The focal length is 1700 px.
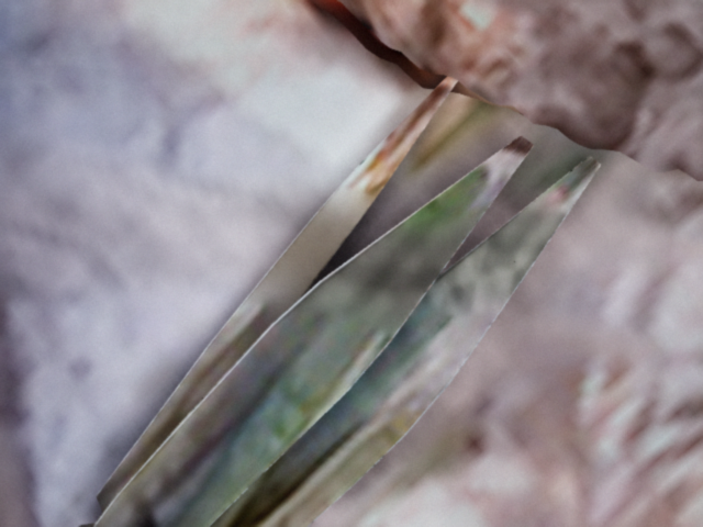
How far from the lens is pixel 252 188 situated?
1.916 feet

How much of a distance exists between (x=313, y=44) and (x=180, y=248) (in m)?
0.084

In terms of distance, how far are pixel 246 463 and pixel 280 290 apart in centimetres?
6.5

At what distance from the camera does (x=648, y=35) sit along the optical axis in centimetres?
54.7

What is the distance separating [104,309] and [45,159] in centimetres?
5.6

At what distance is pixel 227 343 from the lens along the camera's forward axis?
568 mm

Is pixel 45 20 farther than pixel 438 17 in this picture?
Yes

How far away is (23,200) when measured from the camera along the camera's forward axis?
584mm

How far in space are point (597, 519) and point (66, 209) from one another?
8.15 inches

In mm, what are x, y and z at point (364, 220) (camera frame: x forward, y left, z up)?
(587, -4, 15)

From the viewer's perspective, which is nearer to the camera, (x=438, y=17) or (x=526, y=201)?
(x=438, y=17)

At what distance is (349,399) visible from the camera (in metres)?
0.551

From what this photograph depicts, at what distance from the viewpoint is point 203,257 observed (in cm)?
58.2

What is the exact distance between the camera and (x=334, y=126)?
0.589 meters

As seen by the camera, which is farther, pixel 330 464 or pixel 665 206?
pixel 665 206

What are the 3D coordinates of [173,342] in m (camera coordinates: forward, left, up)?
(0.576, 0.061, -0.027)

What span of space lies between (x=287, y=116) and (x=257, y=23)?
35 mm

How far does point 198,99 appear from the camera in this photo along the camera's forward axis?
0.590m

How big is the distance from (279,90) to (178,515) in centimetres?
15.1

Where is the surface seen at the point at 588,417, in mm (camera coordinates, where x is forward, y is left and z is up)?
(590, -82, -54)

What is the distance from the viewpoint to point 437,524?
575mm
